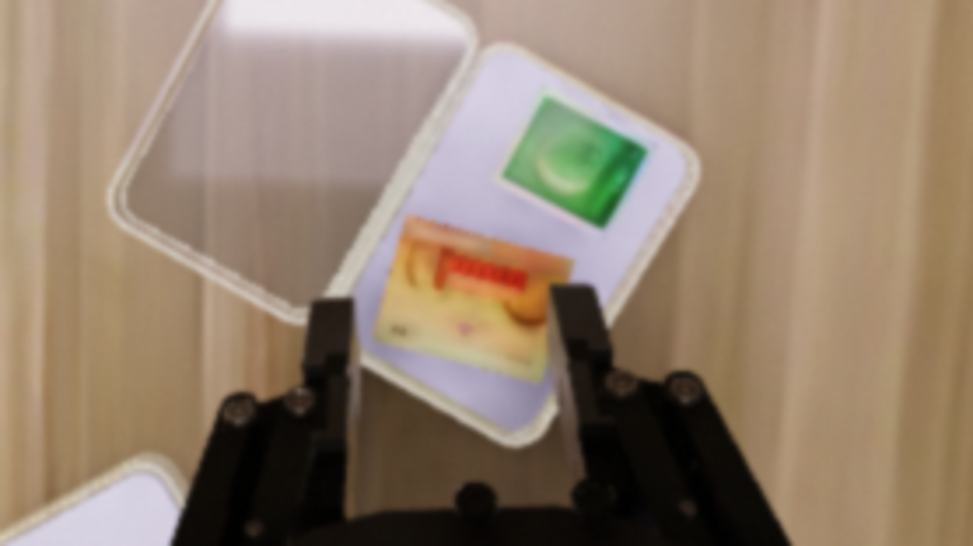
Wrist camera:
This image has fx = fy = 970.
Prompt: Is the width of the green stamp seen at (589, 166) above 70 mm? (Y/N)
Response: N

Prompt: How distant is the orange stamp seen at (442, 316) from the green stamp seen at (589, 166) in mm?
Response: 48 mm

